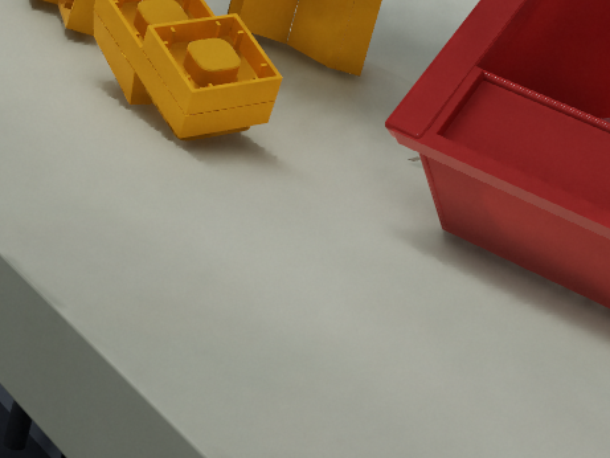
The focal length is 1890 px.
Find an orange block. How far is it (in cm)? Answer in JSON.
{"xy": [162, 24], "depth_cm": 52.9}
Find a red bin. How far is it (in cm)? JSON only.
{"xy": [522, 188], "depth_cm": 47.1}
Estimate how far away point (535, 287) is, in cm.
48.8
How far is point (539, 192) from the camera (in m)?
0.47
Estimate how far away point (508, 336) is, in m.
0.45
